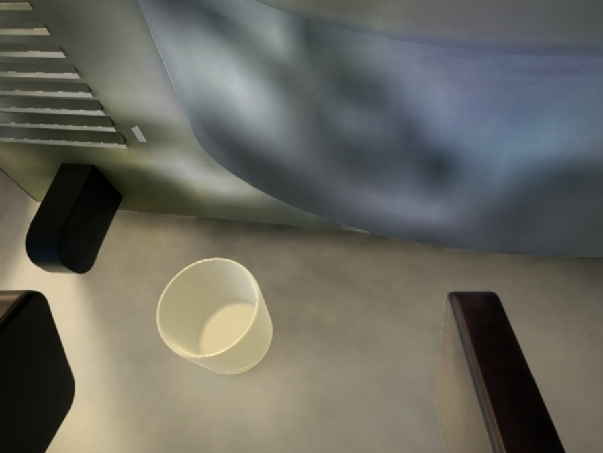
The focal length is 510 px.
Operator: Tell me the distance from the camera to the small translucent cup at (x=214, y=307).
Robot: 22.7 cm
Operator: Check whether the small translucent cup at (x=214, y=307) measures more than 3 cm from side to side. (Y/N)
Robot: Y
